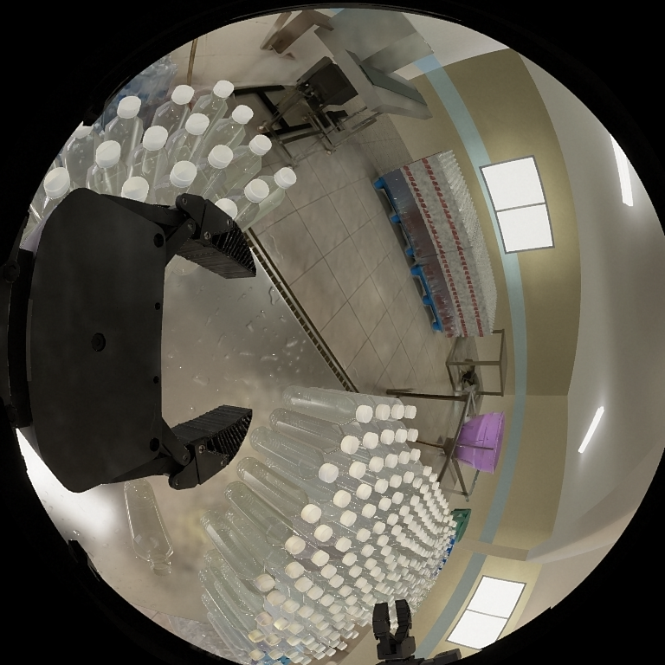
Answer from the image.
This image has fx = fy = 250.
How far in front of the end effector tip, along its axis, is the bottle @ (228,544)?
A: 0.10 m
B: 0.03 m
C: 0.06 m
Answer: A
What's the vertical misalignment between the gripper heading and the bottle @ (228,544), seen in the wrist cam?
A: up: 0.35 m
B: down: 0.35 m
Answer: B
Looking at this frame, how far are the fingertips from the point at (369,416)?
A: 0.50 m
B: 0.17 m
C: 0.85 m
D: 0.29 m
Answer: D
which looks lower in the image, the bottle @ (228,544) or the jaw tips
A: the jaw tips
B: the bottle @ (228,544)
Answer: B
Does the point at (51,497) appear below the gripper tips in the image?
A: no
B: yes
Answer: B
